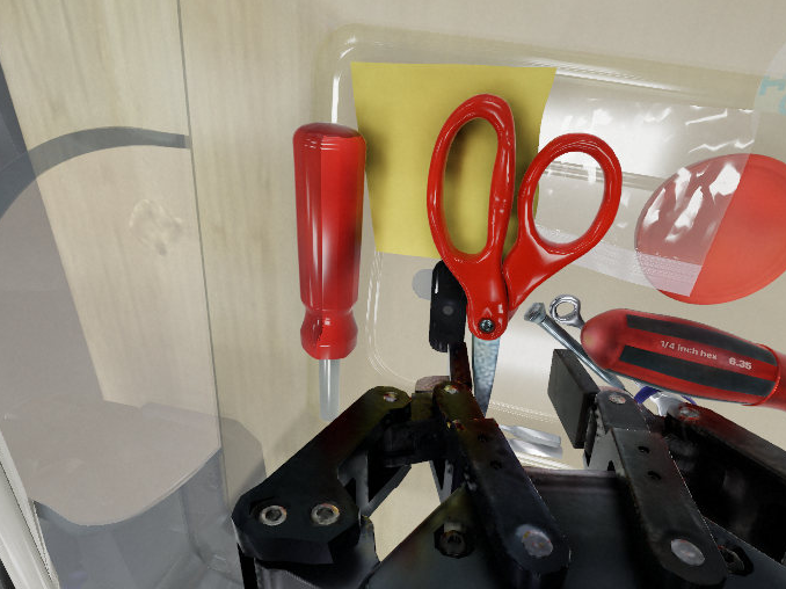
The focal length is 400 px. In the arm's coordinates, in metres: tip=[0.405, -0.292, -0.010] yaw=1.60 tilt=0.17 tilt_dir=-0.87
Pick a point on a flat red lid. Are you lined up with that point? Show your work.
Flat red lid: at (776, 237)
Where the gripper would land: (505, 326)
Gap right in the picture ≈ 0.097 m
Gap up in the picture ≈ 0.055 m
Picture right, in the arm's axes = (cos(yaw), sin(yaw)) = (cos(1.60), sin(1.60)) = (-0.029, 1.000)
Picture up, in the arm's axes = (-sin(yaw), cos(yaw)) = (-1.000, -0.029)
Move = gap right × picture right + gap up × picture up = 0.097 × (-0.029, 1.000) + 0.055 × (-1.000, -0.029) = (-0.058, 0.095) m
New position = tip + move = (0.405, -0.292) + (-0.058, 0.095) = (0.347, -0.197) m
Distance to move = √((-0.058)² + 0.095²) = 0.111 m
Lined up (within 0.02 m)? 0.111 ≥ 0.02, so no
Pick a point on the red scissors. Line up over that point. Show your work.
Red scissors: at (509, 285)
Where the gripper would land: (505, 326)
Gap right in the picture ≈ -0.001 m
Gap up in the picture ≈ 0.030 m
Picture right, in the arm's axes = (cos(yaw), sin(yaw)) = (cos(1.60), sin(1.60)) = (-0.029, 1.000)
Picture up, in the arm's axes = (-sin(yaw), cos(yaw)) = (-1.000, -0.029)
Move = gap right × picture right + gap up × picture up = -0.001 × (-0.029, 1.000) + 0.030 × (-1.000, -0.029) = (-0.030, -0.002) m
New position = tip + move = (0.405, -0.292) + (-0.030, -0.002) = (0.375, -0.294) m
Distance to move = √((-0.030)² + (-0.002)²) = 0.030 m
Lined up before the move (within 0.02 m)? 0.030 ≥ 0.02, so no
